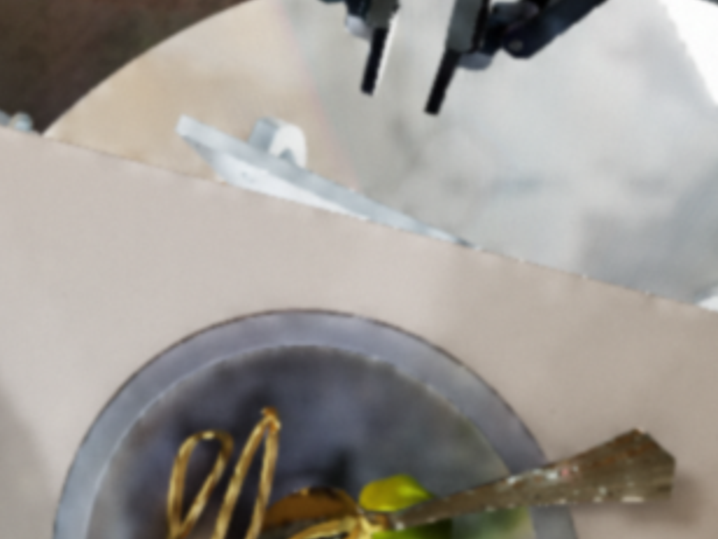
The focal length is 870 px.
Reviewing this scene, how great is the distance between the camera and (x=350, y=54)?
0.751m

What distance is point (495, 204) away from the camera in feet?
2.424

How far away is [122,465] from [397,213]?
15.9 cm

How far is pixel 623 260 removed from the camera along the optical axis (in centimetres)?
73.4

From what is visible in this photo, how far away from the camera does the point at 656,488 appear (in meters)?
0.253

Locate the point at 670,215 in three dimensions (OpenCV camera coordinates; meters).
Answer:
(0.243, -0.045, 0.735)

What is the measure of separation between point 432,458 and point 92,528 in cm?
12.2

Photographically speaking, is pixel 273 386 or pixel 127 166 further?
pixel 273 386

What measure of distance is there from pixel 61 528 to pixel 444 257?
152mm

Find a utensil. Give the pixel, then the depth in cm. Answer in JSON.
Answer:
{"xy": [588, 474], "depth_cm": 26.1}

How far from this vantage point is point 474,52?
13.83 inches

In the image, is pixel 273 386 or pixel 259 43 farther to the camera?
pixel 259 43

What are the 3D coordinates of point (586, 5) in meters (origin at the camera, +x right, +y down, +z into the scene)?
(0.081, -0.095, 0.324)

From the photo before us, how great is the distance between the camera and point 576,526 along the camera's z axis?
281 millimetres

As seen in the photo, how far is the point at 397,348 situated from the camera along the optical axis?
0.284 m

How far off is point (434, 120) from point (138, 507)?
50.1 centimetres

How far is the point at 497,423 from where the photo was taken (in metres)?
0.281

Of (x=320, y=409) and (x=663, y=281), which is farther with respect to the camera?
(x=663, y=281)
